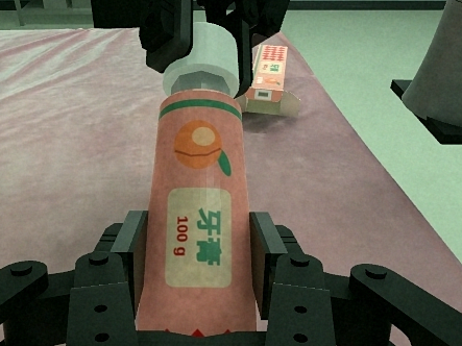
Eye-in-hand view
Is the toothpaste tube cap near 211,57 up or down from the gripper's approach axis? up
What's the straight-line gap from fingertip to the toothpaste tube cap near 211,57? 72 millimetres
